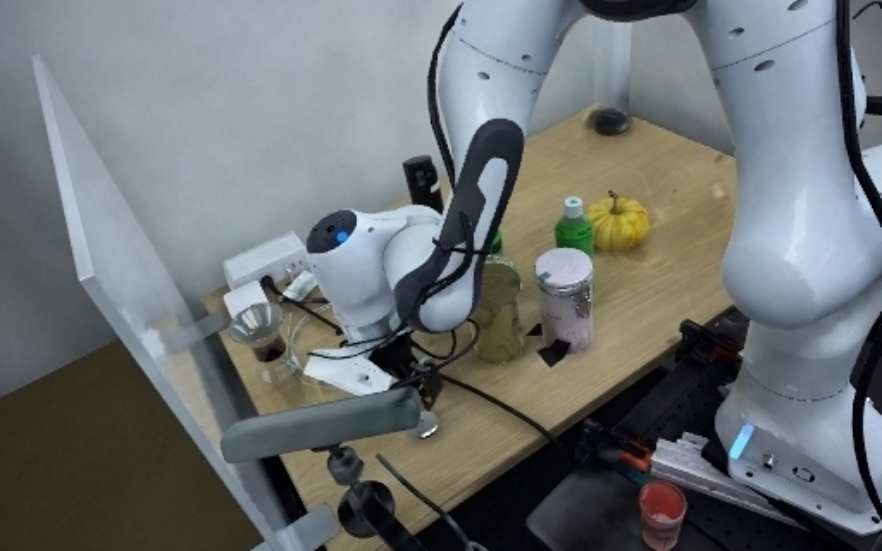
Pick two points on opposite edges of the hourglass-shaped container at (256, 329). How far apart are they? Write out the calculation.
Real size ≈ 6.0 cm
Edge pixels: (241, 337), (278, 318)
Size in pixels = sqrt((278 - 241)^2 + (337 - 318)^2) = 42 px
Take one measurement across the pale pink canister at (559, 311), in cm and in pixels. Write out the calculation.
Real size ≈ 20.0 cm
Edge pixels: (559, 247), (559, 361)
Size in pixels = 361 - 247 = 114 px
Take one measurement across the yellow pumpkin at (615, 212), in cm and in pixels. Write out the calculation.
Real size ≈ 11.7 cm
Edge pixels: (609, 191), (625, 247)
Size in pixels = sqrt((625 - 609)^2 + (247 - 191)^2) = 58 px
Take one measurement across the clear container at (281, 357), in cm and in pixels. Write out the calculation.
Real size ≈ 8.0 cm
Edge pixels: (251, 371), (301, 348)
Size in pixels = sqrt((301 - 251)^2 + (371 - 348)^2) = 55 px
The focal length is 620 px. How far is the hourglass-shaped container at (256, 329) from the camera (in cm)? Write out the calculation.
Distance = focal length * real size / size in pixels = 620 * 6.0 / 42 = 88.6 cm
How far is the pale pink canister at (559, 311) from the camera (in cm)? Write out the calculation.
Distance = focal length * real size / size in pixels = 620 * 20.0 / 114 = 108.8 cm
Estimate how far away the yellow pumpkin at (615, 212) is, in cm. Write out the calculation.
Distance = focal length * real size / size in pixels = 620 * 11.7 / 58 = 125.1 cm
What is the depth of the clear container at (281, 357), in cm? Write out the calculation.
Distance = focal length * real size / size in pixels = 620 * 8.0 / 55 = 90.2 cm
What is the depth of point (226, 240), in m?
1.43
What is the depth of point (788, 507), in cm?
74.2
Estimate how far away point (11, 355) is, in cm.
129.3
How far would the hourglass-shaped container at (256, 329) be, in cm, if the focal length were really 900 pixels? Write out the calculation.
Distance = focal length * real size / size in pixels = 900 * 6.0 / 42 = 128.6 cm
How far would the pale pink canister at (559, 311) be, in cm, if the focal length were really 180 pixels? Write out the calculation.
Distance = focal length * real size / size in pixels = 180 * 20.0 / 114 = 31.6 cm
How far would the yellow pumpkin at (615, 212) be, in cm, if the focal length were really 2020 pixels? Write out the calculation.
Distance = focal length * real size / size in pixels = 2020 * 11.7 / 58 = 407.5 cm
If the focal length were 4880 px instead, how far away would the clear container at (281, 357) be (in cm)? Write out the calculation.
Distance = focal length * real size / size in pixels = 4880 * 8.0 / 55 = 709.8 cm
